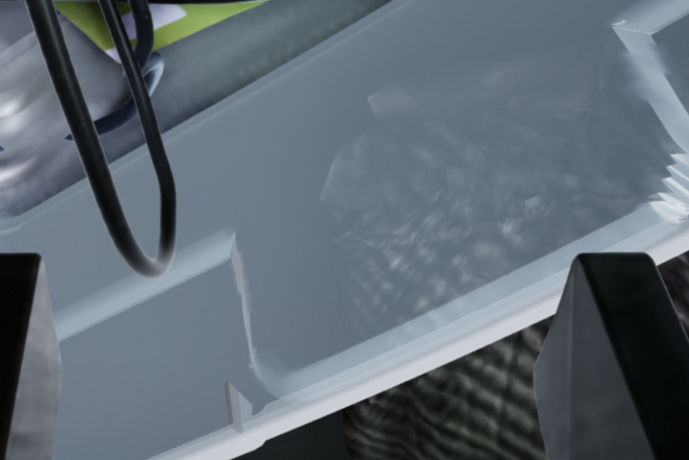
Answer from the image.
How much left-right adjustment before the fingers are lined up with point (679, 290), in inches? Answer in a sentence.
Laterally, point (679, 290) lies away from the gripper tips by 4.5 in to the right.

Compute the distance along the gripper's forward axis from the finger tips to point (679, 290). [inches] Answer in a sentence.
Point (679, 290) lies ahead of the gripper tips, along the gripper axis, by 4.2 in.

